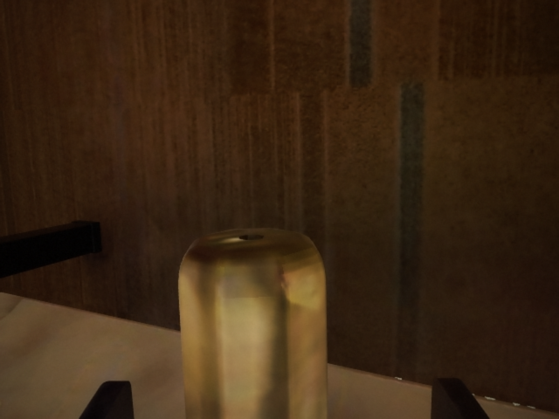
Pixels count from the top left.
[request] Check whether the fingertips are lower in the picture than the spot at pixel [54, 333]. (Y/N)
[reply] Y
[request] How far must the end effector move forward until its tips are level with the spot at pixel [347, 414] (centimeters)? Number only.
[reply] 17.2
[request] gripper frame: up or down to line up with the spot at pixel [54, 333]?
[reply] down
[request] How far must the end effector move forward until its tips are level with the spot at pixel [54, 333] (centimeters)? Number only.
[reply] 32.1
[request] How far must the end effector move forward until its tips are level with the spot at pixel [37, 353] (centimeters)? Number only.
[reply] 27.6
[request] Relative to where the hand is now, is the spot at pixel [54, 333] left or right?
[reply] left
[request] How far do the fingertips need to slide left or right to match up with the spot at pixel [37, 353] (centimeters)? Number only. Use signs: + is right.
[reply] -23.3
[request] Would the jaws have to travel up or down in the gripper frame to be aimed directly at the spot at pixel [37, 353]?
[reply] down
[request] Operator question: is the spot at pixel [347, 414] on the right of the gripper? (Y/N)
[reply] Y
